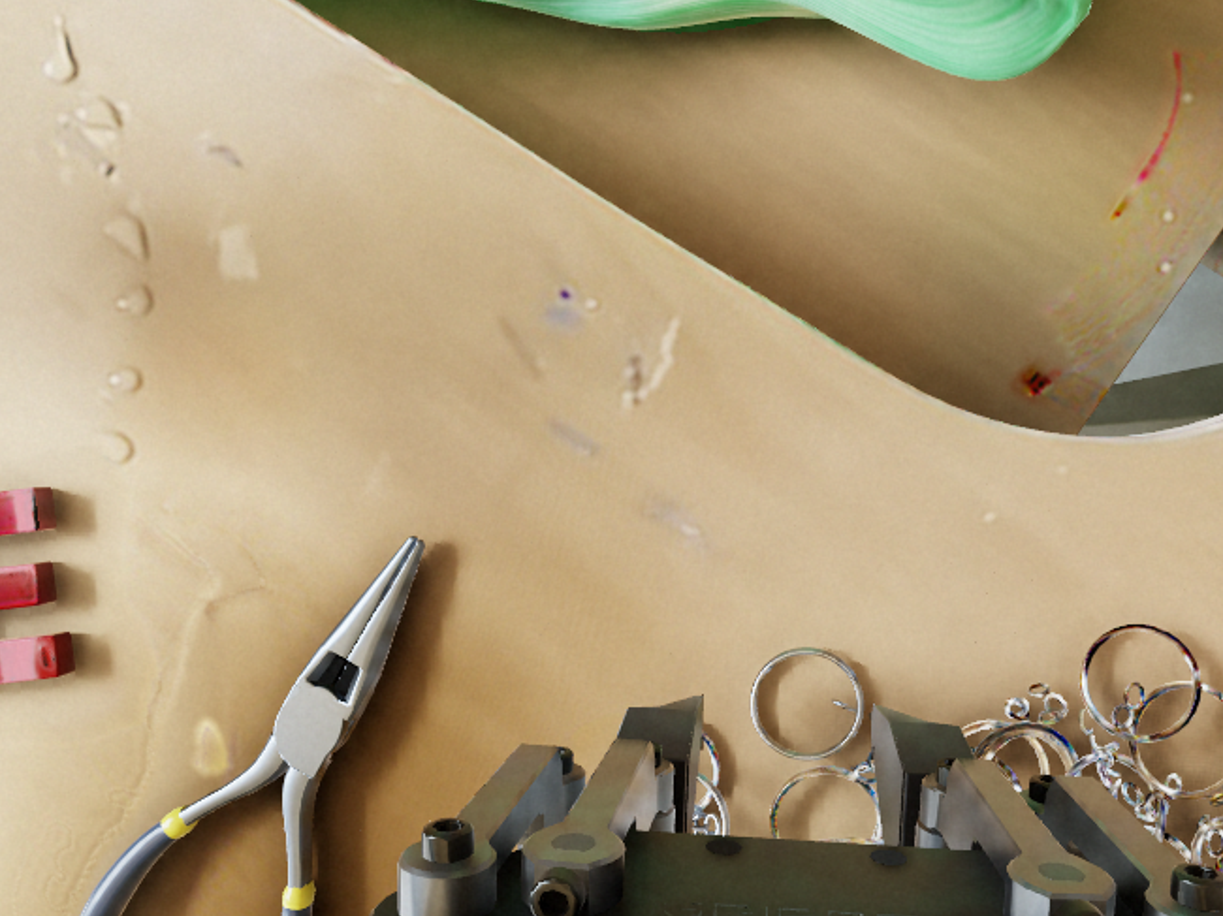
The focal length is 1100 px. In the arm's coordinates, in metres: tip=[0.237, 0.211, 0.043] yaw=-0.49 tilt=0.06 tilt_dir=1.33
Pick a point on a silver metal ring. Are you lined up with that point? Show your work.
Silver metal ring: at (836, 747)
Going straight down, the gripper lands at: (783, 701)
Error right in the picture ≈ 0.011 m
Error up in the picture ≈ -0.009 m
Picture right, in the arm's axes = (cos(yaw), sin(yaw)) = (cos(-0.49), sin(-0.49)) = (0.882, -0.471)
Picture up, in the arm's axes = (-sin(yaw), cos(yaw)) = (0.471, 0.882)
Move = error right × picture right + error up × picture up = 0.011 × (0.882, -0.471) + (-0.009) × (0.471, 0.882) = (0.005, -0.013) m
Target = tip + move = (0.237, 0.211) + (0.005, -0.013) = (0.242, 0.198) m
Length of the move = √(0.005² + (-0.013)²) = 0.014 m
Lined up (within 0.02 m)? 0.014 < 0.02, so yes
